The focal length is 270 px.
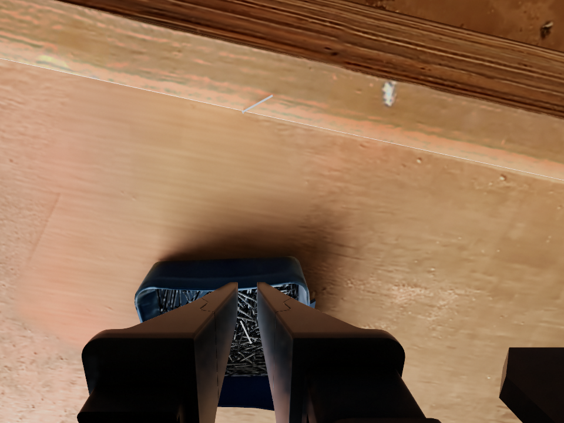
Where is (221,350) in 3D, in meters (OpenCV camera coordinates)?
(-0.023, 0.051, 0.097)

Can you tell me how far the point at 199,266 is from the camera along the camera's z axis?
17.7cm

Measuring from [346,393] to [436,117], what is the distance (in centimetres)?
16.7

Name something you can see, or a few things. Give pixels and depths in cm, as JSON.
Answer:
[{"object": "blue nail tray", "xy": [194, 272], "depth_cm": 17.0}]

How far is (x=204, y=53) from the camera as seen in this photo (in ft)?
0.489

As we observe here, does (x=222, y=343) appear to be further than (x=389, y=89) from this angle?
No

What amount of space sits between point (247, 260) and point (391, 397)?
0.428ft

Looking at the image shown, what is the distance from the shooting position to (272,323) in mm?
93

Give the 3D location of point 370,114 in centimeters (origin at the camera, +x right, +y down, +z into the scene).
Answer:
(5.0, -5.8, 17.0)

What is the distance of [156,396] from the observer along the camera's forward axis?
0.212ft

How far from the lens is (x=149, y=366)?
66 mm

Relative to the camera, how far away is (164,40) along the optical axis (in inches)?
5.69

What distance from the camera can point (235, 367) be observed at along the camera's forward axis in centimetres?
21.1

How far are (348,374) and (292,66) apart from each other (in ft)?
0.497

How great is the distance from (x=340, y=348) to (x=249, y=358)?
0.165 metres

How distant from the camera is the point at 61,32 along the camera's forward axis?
13.7 cm

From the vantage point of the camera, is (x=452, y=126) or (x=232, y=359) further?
(x=232, y=359)

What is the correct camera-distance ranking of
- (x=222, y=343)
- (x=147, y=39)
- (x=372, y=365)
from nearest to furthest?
1. (x=372, y=365)
2. (x=222, y=343)
3. (x=147, y=39)
